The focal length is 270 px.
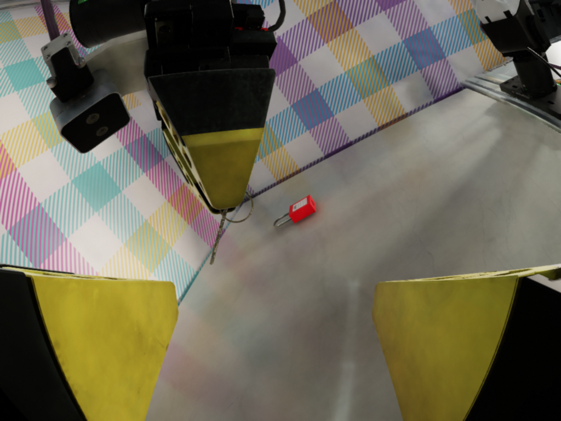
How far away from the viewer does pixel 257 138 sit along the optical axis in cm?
11.1

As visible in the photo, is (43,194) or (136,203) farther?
(136,203)

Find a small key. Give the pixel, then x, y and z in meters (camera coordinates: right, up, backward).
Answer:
[224, 214], at (-0.028, -0.002, -0.133)

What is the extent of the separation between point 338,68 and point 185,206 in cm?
53.3

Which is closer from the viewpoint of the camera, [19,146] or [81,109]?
[81,109]

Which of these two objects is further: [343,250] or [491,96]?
[491,96]

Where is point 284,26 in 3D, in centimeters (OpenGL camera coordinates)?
(1.1, 47.3, -58.4)

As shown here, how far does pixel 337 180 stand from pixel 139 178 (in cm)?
45.3

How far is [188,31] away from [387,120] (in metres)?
0.656

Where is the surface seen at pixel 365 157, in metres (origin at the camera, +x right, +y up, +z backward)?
(0.175, 0.109, -0.530)

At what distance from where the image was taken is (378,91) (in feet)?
2.043

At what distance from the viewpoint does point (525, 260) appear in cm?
15.5

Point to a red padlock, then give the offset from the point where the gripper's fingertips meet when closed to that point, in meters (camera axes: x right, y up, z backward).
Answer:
[304, 210], offset (0.045, 0.031, -0.385)

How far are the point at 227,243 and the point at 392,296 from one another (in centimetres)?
57.9

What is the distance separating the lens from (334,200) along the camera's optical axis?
465mm

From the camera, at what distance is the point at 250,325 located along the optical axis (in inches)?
12.71

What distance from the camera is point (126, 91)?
154 mm

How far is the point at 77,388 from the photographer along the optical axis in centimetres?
3.2

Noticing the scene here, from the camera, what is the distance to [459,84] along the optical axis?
54.5cm
